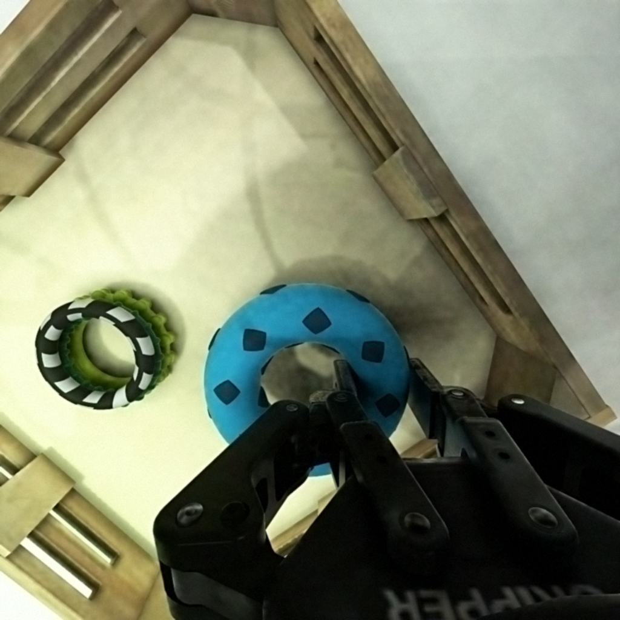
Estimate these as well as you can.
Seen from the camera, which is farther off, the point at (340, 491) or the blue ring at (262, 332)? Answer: the blue ring at (262, 332)
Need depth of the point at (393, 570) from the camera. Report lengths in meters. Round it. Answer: 0.06 m
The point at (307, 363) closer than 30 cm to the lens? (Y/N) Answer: Y
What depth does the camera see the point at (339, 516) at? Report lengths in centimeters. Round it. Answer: 8 cm
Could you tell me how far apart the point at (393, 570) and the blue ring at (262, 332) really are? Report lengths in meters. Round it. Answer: 0.09 m
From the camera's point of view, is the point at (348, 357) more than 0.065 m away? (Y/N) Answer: Y
